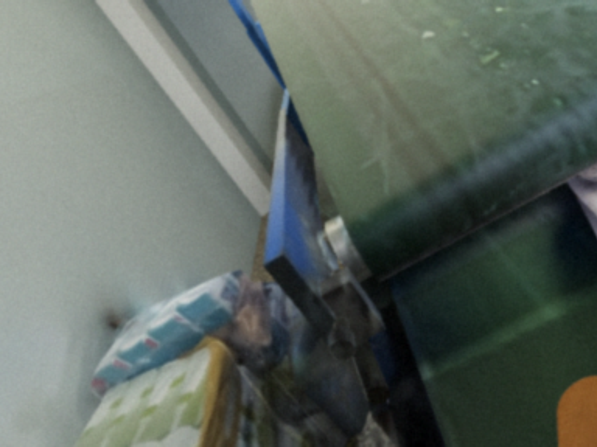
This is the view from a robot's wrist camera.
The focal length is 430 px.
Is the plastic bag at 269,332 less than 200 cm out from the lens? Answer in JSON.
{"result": true}

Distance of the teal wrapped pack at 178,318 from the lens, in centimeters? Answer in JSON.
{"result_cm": 97.7}

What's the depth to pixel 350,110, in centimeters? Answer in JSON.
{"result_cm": 31.0}

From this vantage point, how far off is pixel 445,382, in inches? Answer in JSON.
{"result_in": 9.2}

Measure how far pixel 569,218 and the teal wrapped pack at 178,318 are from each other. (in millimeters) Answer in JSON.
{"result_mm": 861}

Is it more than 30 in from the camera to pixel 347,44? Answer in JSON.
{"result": false}

